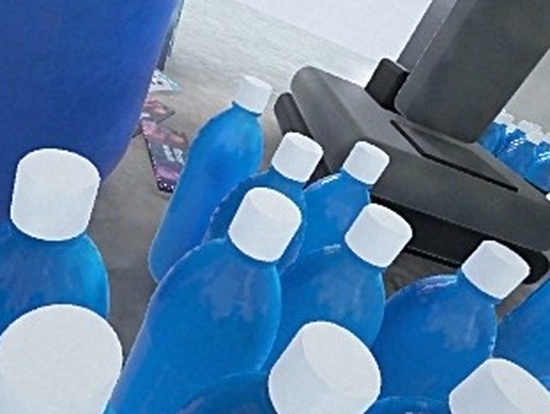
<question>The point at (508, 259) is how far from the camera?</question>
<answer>0.292 m</answer>
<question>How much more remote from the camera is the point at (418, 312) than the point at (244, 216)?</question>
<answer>0.105 m</answer>
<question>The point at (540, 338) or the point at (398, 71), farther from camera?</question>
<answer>the point at (398, 71)</answer>
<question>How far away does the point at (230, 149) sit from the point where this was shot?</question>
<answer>0.393 m</answer>
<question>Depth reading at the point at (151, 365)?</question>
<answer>0.231 m</answer>
